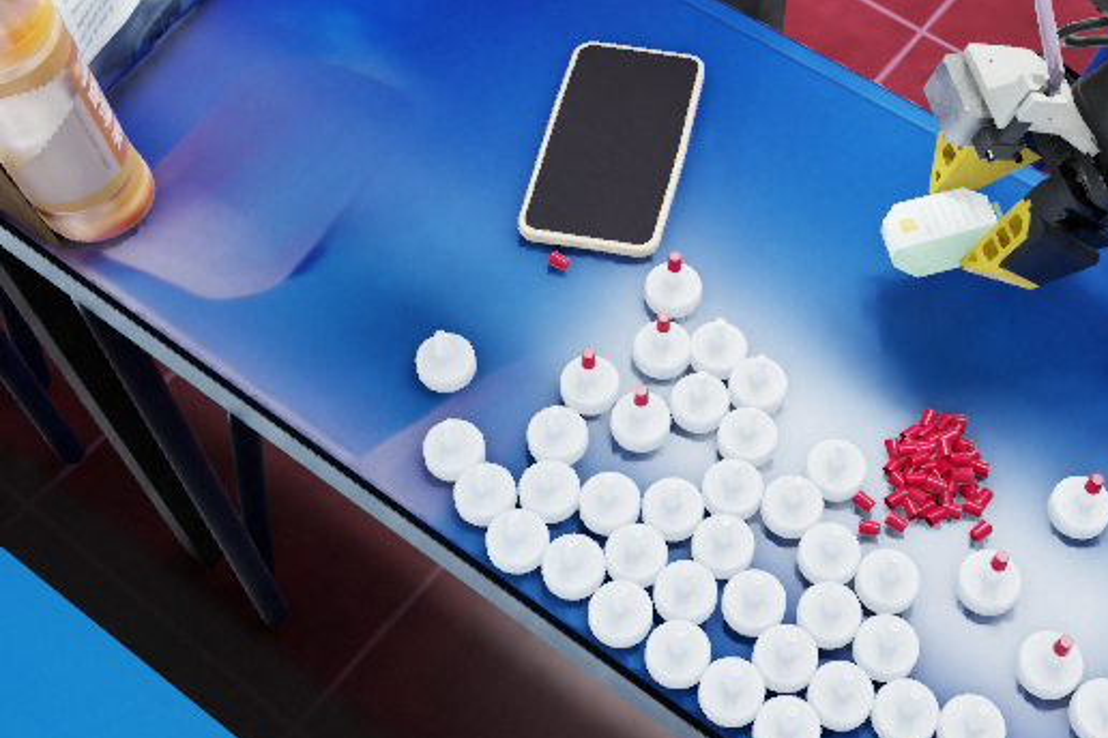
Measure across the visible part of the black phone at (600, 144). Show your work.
Actual size ≈ 8.6 cm
Opposite edges: (548, 129), (680, 169)
Size in pixels = √((680 - 548)² + (169 - 129)²) = 138 px
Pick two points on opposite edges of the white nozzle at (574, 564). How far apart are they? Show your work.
Actual size ≈ 3.3 cm
Opposite edges: (550, 589), (596, 543)
Size in pixels = √((596 - 550)² + (589 - 543)²) = 65 px
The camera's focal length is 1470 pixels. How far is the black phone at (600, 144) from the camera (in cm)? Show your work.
Distance = focal length × actual size / size in pixels = 1470 × 8.6 / 138 = 91.6 cm
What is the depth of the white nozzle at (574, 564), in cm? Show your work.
Distance = focal length × actual size / size in pixels = 1470 × 3.3 / 65 = 74.6 cm
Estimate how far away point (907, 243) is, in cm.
80.4
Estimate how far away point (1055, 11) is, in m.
2.038
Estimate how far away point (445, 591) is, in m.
1.559
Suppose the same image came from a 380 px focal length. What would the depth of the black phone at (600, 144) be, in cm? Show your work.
Distance = focal length × actual size / size in pixels = 380 × 8.6 / 138 = 23.7 cm
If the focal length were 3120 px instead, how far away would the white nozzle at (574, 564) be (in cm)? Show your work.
Distance = focal length × actual size / size in pixels = 3120 × 3.3 / 65 = 158.4 cm
